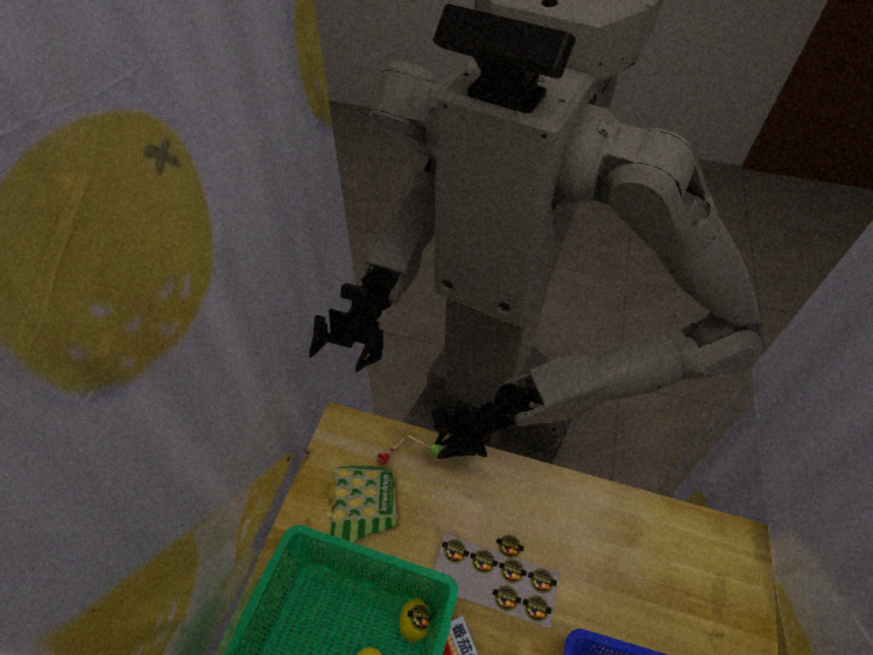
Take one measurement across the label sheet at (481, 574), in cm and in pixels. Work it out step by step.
True size ≈ 24.3 cm
Edge pixels: (436, 559), (554, 600)
Apparent size = √((554 − 436)² + (600 − 559)²) = 125 px
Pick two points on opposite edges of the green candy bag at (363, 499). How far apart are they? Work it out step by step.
True size ≈ 15.5 cm
Edge pixels: (363, 465), (363, 537)
Apparent size = 537 − 465 = 72 px
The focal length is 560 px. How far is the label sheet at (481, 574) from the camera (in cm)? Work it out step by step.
Distance from the camera = focal length × true size ÷ apparent size = 560 × 24.3 ÷ 125 = 108.9 cm
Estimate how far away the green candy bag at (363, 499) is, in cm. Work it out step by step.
Distance from the camera = focal length × true size ÷ apparent size = 560 × 15.5 ÷ 72 = 120.6 cm
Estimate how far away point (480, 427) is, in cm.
109.9
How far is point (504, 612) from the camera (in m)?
1.080
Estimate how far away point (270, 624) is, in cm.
104.2
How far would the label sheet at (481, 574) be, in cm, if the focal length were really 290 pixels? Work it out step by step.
Distance from the camera = focal length × true size ÷ apparent size = 290 × 24.3 ÷ 125 = 56.4 cm
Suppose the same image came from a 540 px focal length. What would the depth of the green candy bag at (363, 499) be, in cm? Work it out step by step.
Distance from the camera = focal length × true size ÷ apparent size = 540 × 15.5 ÷ 72 = 116.2 cm
